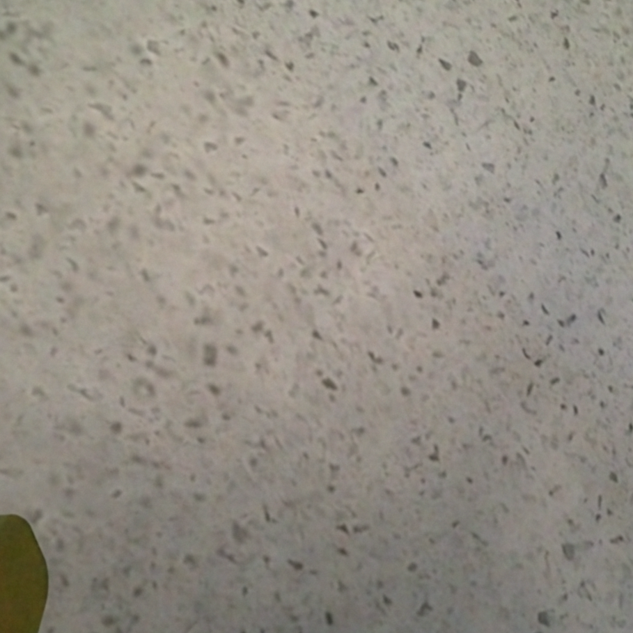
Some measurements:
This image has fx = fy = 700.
Question: gripper axis vs the surface at (313,202): inside 0.03 metres? Reply YES or NO.
Answer: YES

Question: How far forward, along the gripper's axis, is the surface at (307,360) from the tips of the jaws? (in m) A rough figure will do.
Answer: approx. 0.07 metres

Question: How much more must the gripper move forward for its fingers to be level with the surface at (313,202)? (in m) A rough figure will do.
Answer: approx. 0.10 metres

